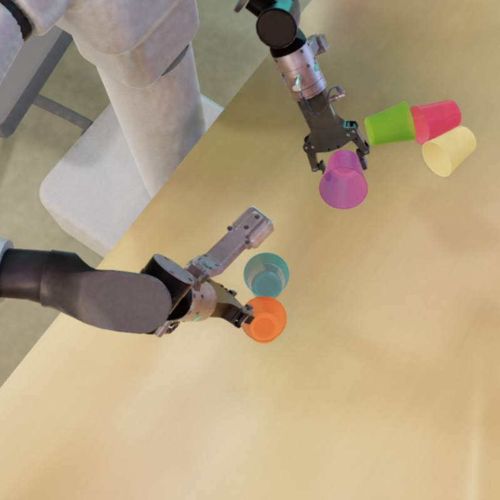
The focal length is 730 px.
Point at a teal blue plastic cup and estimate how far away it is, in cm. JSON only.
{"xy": [269, 265], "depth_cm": 125.0}
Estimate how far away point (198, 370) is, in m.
1.229
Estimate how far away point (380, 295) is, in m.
1.292
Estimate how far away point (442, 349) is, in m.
1.272
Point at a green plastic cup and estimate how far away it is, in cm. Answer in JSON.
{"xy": [383, 131], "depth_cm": 133.2}
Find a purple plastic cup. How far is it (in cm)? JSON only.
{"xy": [334, 186], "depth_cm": 117.7}
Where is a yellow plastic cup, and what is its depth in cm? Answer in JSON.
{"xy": [457, 144], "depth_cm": 132.4}
